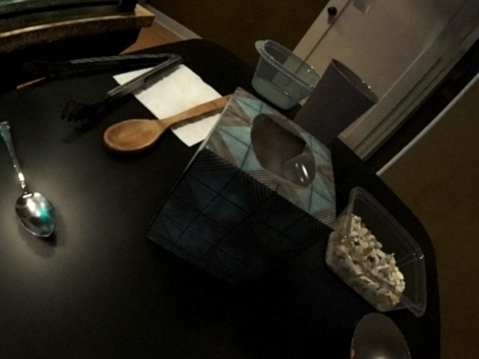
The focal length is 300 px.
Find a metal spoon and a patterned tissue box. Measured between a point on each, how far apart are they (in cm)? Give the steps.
Metal spoon: at (38, 208), depth ≈ 24.7 cm
Patterned tissue box: at (267, 194), depth ≈ 20.1 cm
Gap in the image plane ≈ 19.4 cm
Depth gap = 24.7 - 20.1 = 4.6 cm
Total distance = √(gap in the image plane² + depth gap²) = √(19.4² + 4.6²) = 19.9 cm
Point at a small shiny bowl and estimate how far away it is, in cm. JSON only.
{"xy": [375, 354], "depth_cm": 29.6}
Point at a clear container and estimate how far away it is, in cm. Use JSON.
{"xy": [344, 256], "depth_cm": 34.5}
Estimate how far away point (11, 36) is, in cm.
29.6
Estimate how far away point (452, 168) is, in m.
0.74
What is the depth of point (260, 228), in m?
0.23
